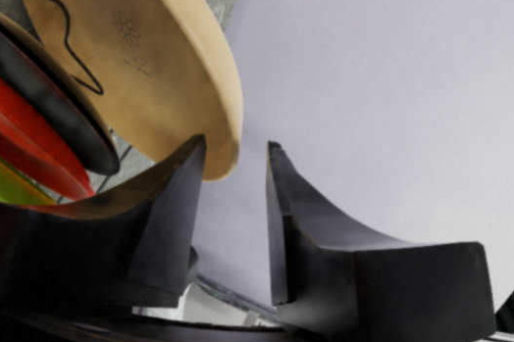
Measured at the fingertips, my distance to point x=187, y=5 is 6 cm.
